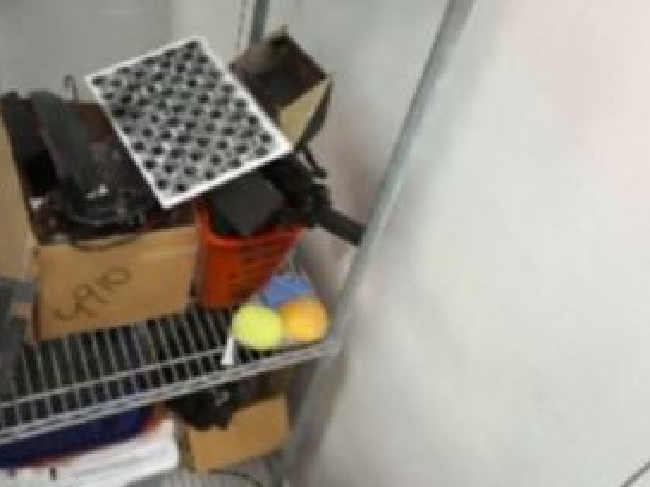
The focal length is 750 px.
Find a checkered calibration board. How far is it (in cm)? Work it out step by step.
Position in the image: (189, 96)
Endpoints: (129, 150), (240, 81)
Size in the image = √((240 − 129)² + (150 − 81)²) = 131 px
Real size ≈ 20.1 cm
Distance from the camera = focal length × real size ÷ size in the image = 750 × 20.1 ÷ 131 = 115.1 cm
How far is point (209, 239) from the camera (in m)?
1.065
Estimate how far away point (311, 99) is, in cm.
112.2
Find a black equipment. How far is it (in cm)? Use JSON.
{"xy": [46, 175], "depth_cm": 102.4}
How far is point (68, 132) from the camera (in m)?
1.050
